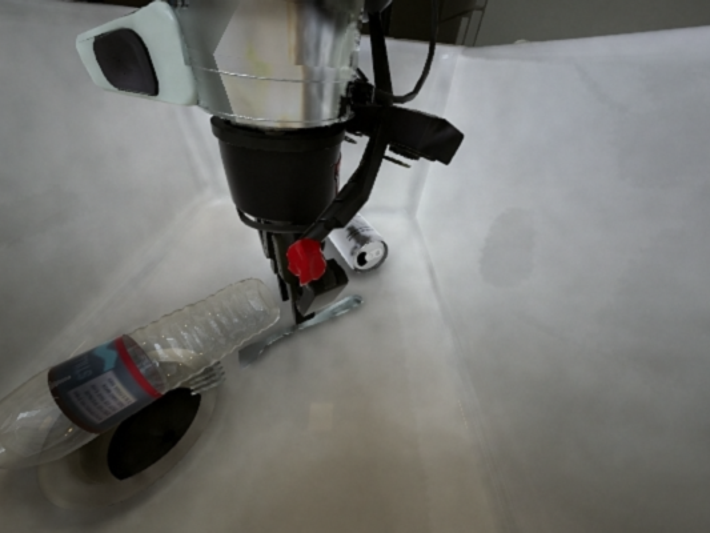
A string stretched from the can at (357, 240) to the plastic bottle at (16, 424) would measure 286 millimeters.
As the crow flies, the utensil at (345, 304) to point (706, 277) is 247 millimeters.
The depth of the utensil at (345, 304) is 292 millimeters.
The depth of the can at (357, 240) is 305 millimeters.
